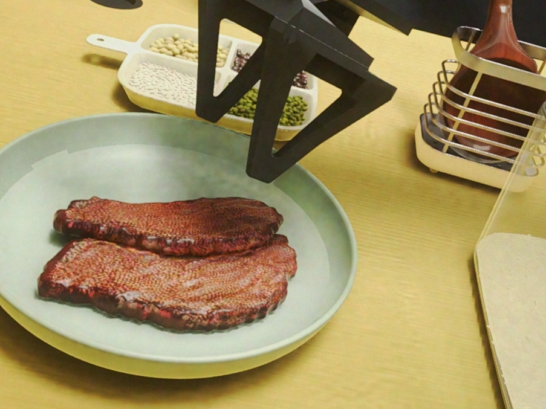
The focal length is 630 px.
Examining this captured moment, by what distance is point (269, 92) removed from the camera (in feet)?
0.937

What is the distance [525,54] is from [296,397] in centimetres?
34.1

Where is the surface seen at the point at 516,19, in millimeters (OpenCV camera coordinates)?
(460, -350, 1191)

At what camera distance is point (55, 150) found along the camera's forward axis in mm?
385

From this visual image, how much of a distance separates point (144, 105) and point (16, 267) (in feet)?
0.663

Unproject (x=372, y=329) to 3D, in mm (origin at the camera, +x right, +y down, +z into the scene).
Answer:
(55, 70, 352)

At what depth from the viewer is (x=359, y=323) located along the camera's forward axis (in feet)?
1.159

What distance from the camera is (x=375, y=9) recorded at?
29.1 centimetres

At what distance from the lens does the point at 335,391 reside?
12.21 inches

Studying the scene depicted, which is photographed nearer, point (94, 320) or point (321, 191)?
point (94, 320)

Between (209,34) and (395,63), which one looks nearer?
(209,34)

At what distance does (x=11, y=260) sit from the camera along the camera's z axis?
0.318 m

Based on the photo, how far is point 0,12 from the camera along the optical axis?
1.878ft

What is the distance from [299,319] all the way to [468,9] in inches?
39.99

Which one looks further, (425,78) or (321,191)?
(425,78)

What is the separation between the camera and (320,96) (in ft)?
1.924

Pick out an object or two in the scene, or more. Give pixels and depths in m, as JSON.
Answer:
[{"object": "silver wire basket", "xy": [430, 133], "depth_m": 0.501}, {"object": "brown meat slice", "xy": [191, 221], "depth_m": 0.353}, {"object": "white rice", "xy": [175, 83], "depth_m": 0.511}]

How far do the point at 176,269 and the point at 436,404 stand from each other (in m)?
0.149
